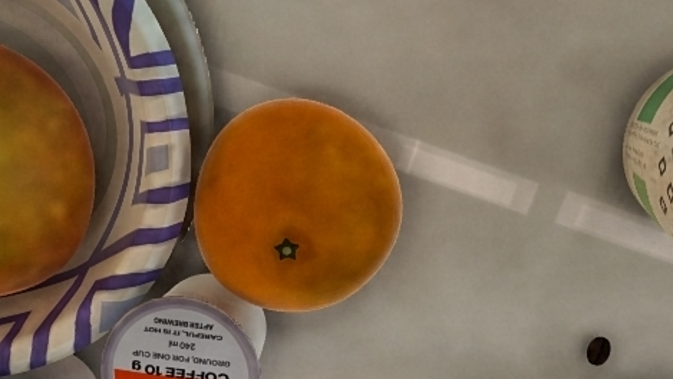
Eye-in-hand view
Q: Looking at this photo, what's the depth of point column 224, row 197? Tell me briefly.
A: Estimated at 21.4 centimeters.
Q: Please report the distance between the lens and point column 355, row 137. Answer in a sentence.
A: It's about 22.2 centimeters away.
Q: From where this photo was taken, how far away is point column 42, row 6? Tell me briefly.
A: Roughly 25.5 centimeters from the viewpoint.
